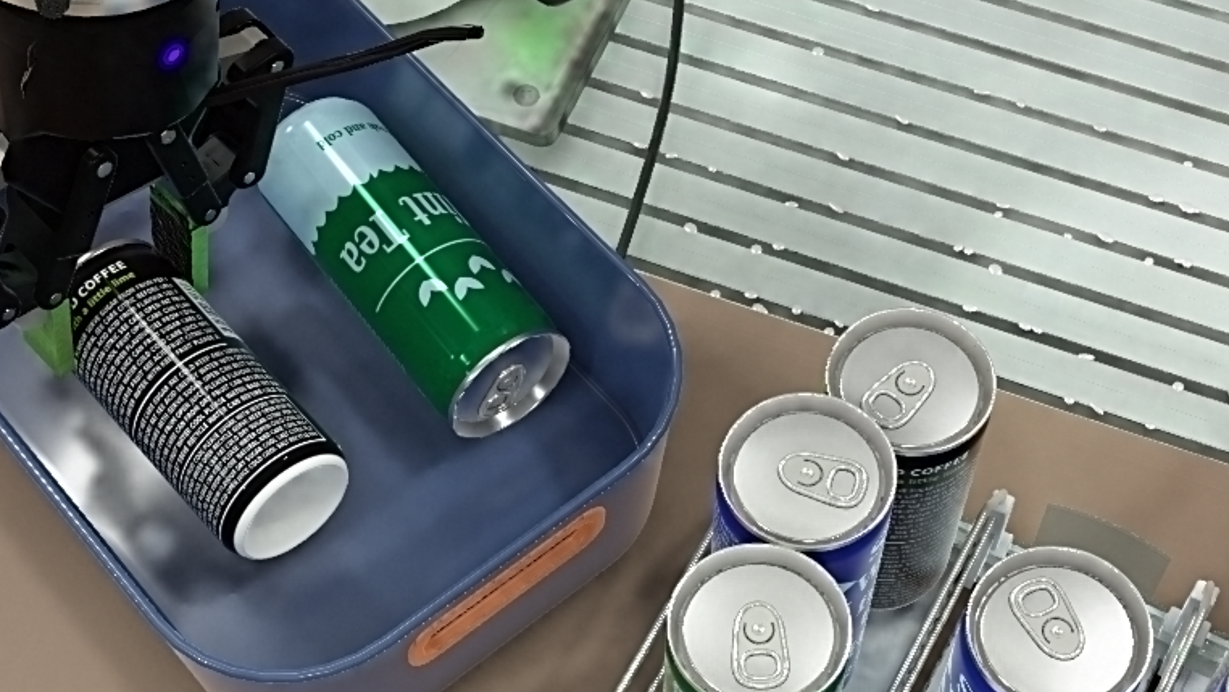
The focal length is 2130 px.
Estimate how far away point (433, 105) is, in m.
0.770
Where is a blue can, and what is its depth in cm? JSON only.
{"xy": [1083, 649], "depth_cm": 59.7}
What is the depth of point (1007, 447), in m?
0.788
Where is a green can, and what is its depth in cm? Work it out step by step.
Location: (344, 197)
Endpoints: (284, 120), (532, 409)
Apparent span = sqrt((532 - 284)**2 + (409 - 120)**2) = 381 px
Actual span ~ 14.0 cm
Distance = focal length * actual span / apparent span = 2130 * 14.0 / 381 = 78.3 cm
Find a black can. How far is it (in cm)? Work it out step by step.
Location: (158, 397)
Endpoints: (138, 448), (248, 347)
Apparent span = sqrt((248 - 138)**2 + (448 - 347)**2) = 149 px
Actual span ~ 5.2 cm
Distance = focal length * actual span / apparent span = 2130 * 5.2 / 149 = 74.3 cm
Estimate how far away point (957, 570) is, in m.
0.672
